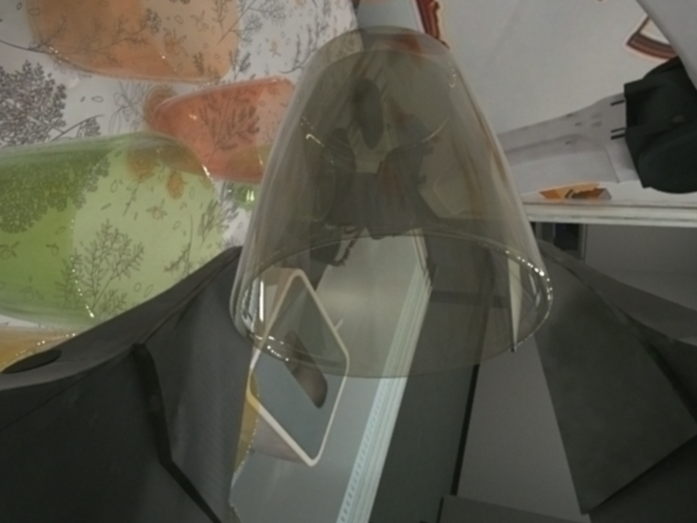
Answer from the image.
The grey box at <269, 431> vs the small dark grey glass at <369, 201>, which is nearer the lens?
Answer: the small dark grey glass
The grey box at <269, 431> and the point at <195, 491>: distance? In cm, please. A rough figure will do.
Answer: 39 cm
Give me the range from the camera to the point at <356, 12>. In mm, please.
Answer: 779 mm
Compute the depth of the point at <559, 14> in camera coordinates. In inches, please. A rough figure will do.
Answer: 27 in
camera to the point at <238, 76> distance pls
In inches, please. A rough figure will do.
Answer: 19 in
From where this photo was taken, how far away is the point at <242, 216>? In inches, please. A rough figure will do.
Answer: 20 in
